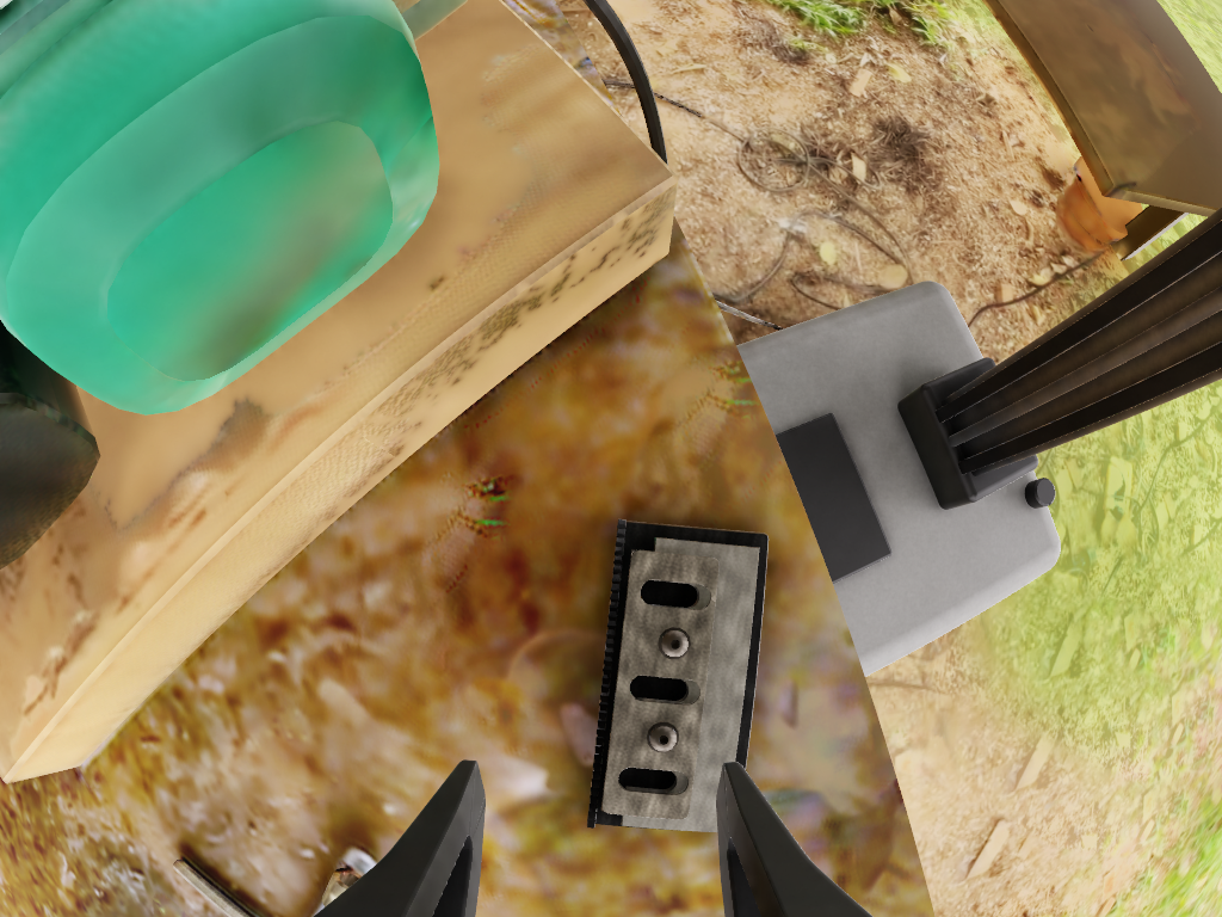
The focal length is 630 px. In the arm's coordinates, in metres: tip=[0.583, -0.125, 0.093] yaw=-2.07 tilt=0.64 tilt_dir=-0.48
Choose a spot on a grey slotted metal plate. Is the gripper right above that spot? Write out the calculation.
Grey slotted metal plate: pixel (714, 641)
Spot straight below the gripper: (605, 728)
Error right in the image ≈ 0.029 m
Error up in the image ≈ 0.025 m
Image right, in the arm's axes = (cos(yaw), sin(yaw)) = (cos(-2.07), sin(-2.07)) = (-0.479, -0.878)
Image up, in the arm's axes = (-sin(yaw), cos(yaw)) = (0.878, -0.479)
Move = error right * image right + error up * image up = 0.029 * (-0.479, -0.878) + 0.025 * (0.878, -0.479) = (0.008, -0.037) m
Goal = tip + move = (0.583, -0.125) + (0.008, -0.037) = (0.591, -0.162) m
Distance to move = sqrt(0.008^2 + (-0.037)^2) = 0.038 m
Lined up (within 0.02 m)? 0.038 >= 0.02, so no
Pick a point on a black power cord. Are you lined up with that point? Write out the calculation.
Black power cord: pixel (628, 55)
Spot straight below the gripper: (605, 728)
Error right in the image ≈ 0.009 m
Error up in the image ≈ 0.220 m
Image right, in the arm's axes = (cos(yaw), sin(yaw)) = (cos(-2.07), sin(-2.07)) = (-0.479, -0.878)
Image up, in the arm's axes = (-sin(yaw), cos(yaw)) = (0.878, -0.479)
Move = error right * image right + error up * image up = 0.009 * (-0.479, -0.878) + 0.220 * (0.878, -0.479) = (0.189, -0.113) m
Goal = tip + move = (0.583, -0.125) + (0.189, -0.113) = (0.772, -0.238) m
Distance to move = sqrt(0.189^2 + (-0.113)^2) = 0.220 m
Lined up (within 0.02 m)? 0.220 >= 0.02, so no
